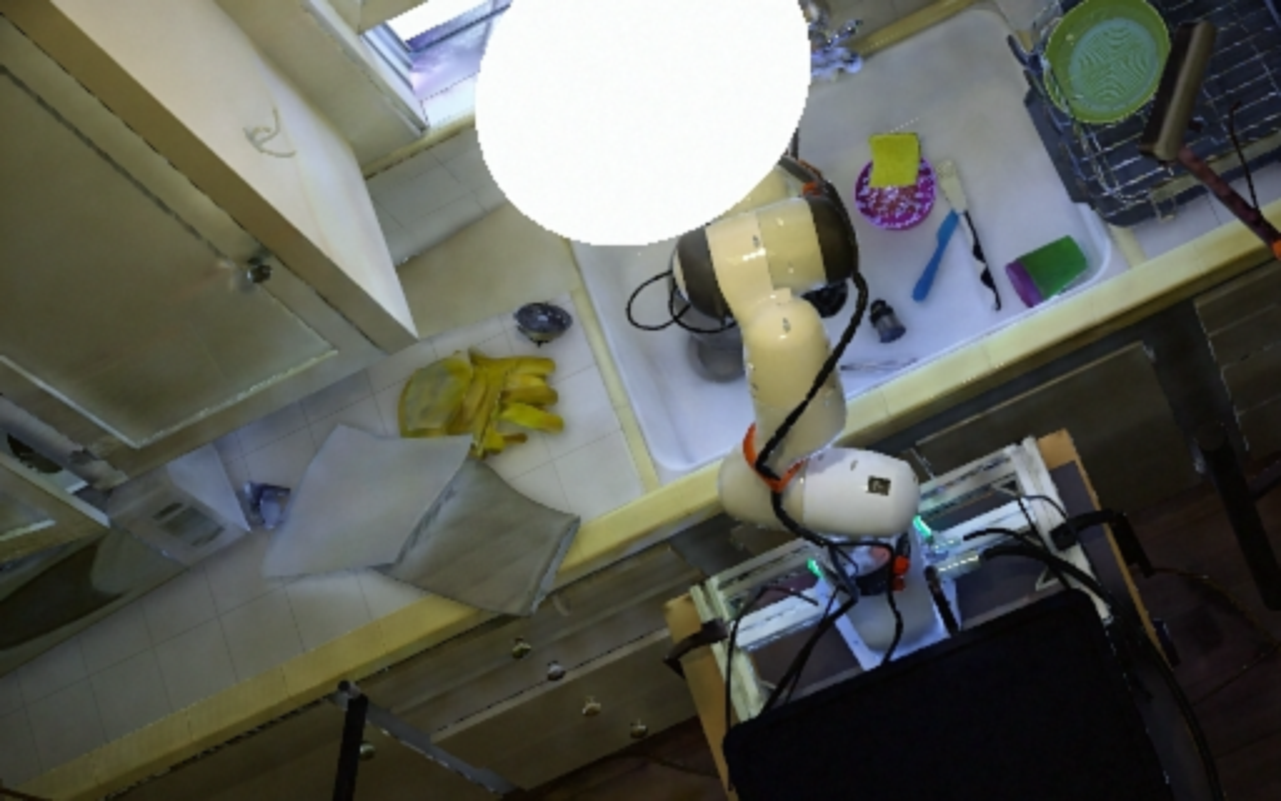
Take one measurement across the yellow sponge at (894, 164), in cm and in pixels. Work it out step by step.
Real size ≈ 7.6 cm
Endpoints: (894, 133), (894, 184)
Apparent size = 184 − 133 = 51 px
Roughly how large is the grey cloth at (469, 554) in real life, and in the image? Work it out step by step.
Real size ≈ 18.3 cm
Endpoints: (448, 597), (505, 483)
Apparent size = √((505 − 448)² + (597 − 483)²) = 127 px
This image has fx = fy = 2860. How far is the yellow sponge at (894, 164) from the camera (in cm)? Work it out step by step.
Distance from the camera = focal length × real size ÷ apparent size = 2860 × 7.6 ÷ 51 = 426.2 cm
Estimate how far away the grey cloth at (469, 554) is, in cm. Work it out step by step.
Distance from the camera = focal length × real size ÷ apparent size = 2860 × 18.3 ÷ 127 = 412.1 cm
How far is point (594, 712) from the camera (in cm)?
444.4
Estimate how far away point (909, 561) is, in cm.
367.0
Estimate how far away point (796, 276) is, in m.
3.322
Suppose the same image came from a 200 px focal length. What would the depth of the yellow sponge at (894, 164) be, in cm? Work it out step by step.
Distance from the camera = focal length × real size ÷ apparent size = 200 × 7.6 ÷ 51 = 29.8 cm
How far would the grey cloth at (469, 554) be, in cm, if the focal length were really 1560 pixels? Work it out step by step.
Distance from the camera = focal length × real size ÷ apparent size = 1560 × 18.3 ÷ 127 = 224.8 cm
